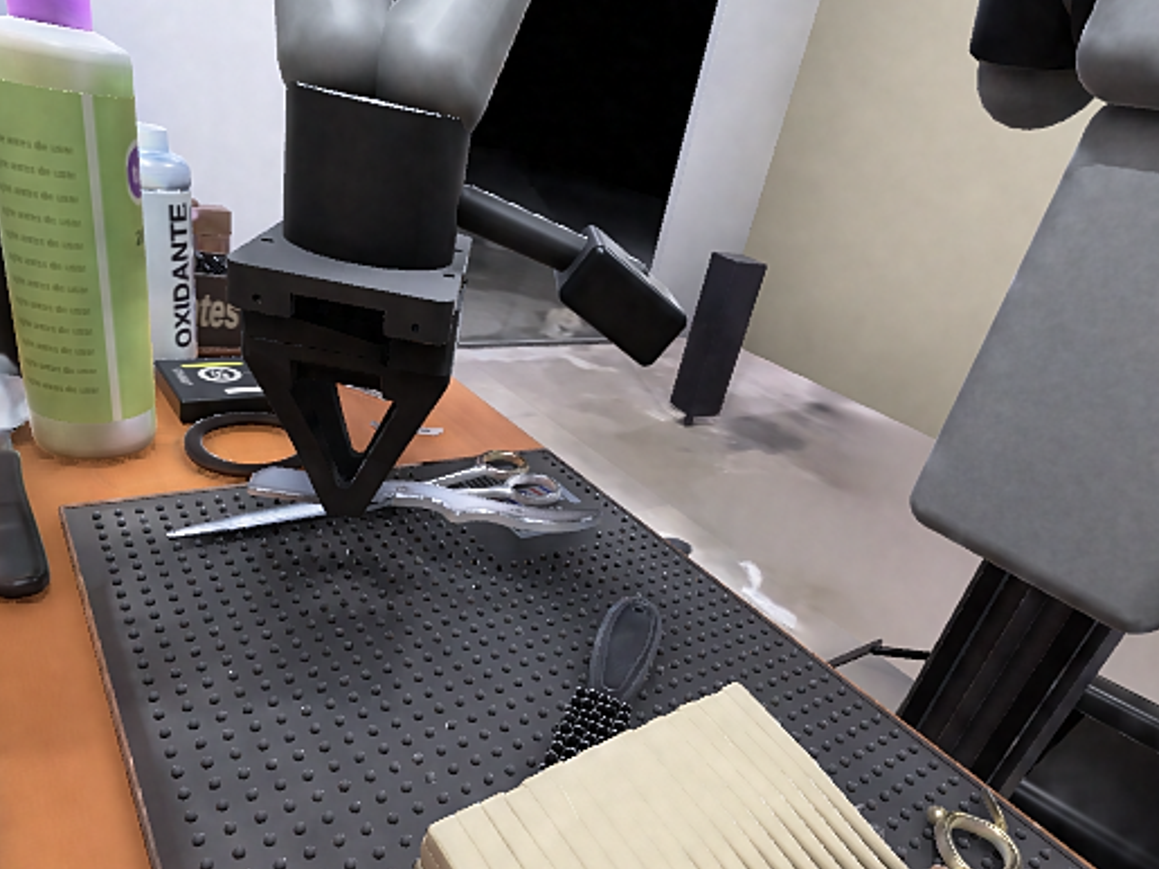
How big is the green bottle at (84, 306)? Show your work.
True span ≈ 17.5 cm
Edges: (47, 22), (105, 461)
Apparent span = √((105 - 47)² + (461 - 22)²) = 443 px
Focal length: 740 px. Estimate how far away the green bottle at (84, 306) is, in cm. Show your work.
Distance from the camera = focal length · true span / apparent span = 740 · 17.5 / 443 = 29.2 cm
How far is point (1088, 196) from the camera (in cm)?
43.2
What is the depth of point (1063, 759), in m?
1.055
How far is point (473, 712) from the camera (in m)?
0.254
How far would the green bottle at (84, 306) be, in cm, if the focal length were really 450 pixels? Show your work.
Distance from the camera = focal length · true span / apparent span = 450 · 17.5 / 443 = 17.8 cm
